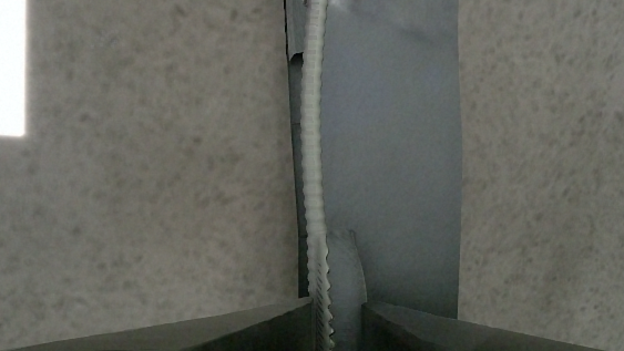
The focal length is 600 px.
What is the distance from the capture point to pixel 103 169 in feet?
0.718

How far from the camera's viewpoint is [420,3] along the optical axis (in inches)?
4.90

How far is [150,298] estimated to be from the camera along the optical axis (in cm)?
23.3

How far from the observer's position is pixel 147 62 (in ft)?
0.701

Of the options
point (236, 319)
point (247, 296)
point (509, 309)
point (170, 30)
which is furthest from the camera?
point (509, 309)

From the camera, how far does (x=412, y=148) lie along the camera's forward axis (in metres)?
0.127

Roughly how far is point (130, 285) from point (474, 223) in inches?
5.59

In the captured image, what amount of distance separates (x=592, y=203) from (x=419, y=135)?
17.3 cm

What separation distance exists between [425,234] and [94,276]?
0.145 metres

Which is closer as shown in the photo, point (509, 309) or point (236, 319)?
point (236, 319)

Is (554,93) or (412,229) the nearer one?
(412,229)

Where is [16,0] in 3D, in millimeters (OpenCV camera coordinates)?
(-96, -57, 202)

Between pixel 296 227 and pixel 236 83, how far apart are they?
6.1 centimetres

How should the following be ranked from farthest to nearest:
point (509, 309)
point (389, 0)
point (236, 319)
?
point (509, 309), point (389, 0), point (236, 319)

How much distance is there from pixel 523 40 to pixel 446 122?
0.133m

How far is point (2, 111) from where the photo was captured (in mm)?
208

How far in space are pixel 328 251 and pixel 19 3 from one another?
14.6cm

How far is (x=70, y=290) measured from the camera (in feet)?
0.743

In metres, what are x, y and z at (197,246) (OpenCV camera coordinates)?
(-0.043, 0.027, 0.232)

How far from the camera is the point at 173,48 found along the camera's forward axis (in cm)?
21.4

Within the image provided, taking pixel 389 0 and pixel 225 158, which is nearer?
pixel 389 0

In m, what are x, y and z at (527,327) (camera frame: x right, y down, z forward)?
(0.100, 0.070, 0.271)

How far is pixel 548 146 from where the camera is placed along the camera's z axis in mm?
252
